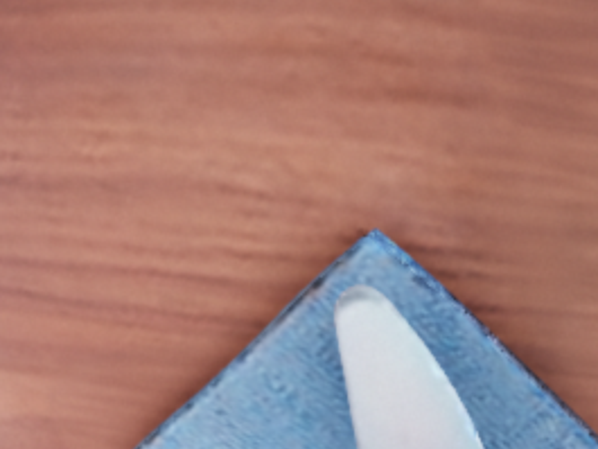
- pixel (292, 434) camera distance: 15.3 cm
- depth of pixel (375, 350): 11.4 cm
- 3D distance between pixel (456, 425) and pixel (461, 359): 2.8 cm
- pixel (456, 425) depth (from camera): 11.5 cm
